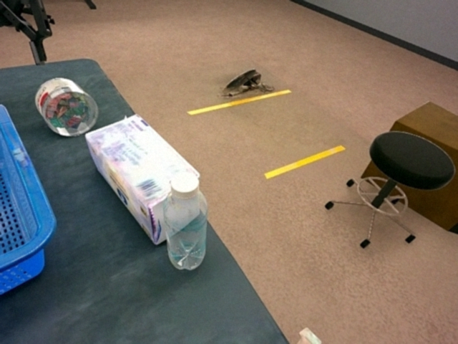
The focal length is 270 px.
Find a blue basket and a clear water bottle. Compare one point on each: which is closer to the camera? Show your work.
Blue basket: at (29, 256), depth ≈ 28.6 cm
Clear water bottle: at (186, 237), depth ≈ 32.1 cm
Depths: 28.6 < 32.1
Closer: blue basket
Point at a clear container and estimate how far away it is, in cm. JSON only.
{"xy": [40, 94], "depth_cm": 52.9}
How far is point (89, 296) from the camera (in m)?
0.354
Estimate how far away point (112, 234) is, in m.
0.420
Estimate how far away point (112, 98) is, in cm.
69.3
